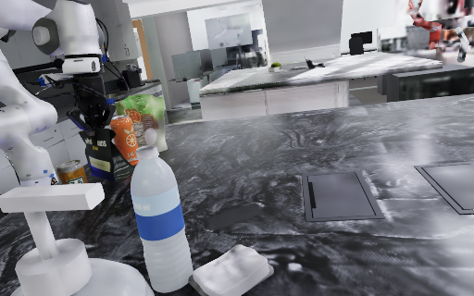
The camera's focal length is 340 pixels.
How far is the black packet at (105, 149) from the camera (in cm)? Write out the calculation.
True size ≈ 14.5 cm
Endpoints: (98, 128), (116, 181)
Size in the image = √((116 − 98)² + (181 − 128)²) = 56 px
Depth = focal length × true size ÷ size in the image = 340 × 14.5 ÷ 56 = 88.0 cm
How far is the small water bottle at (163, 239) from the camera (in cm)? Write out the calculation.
True size ≈ 19.0 cm
Endpoints: (148, 159), (174, 290)
Size in the image = √((174 − 148)² + (290 − 159)²) = 134 px
Depth = focal length × true size ÷ size in the image = 340 × 19.0 ÷ 134 = 48.2 cm
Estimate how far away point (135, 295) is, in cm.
20.2
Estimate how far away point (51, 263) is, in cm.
18.4
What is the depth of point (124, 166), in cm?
91.0
